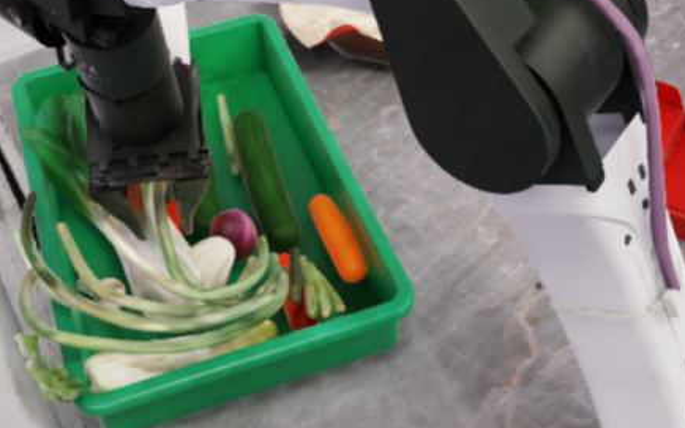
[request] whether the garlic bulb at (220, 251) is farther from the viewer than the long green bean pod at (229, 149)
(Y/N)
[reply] N
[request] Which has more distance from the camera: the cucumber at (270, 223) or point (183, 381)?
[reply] cucumber at (270, 223)
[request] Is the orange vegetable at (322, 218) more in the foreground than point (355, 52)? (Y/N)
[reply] Y
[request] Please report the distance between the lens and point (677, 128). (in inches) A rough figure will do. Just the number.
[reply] 33
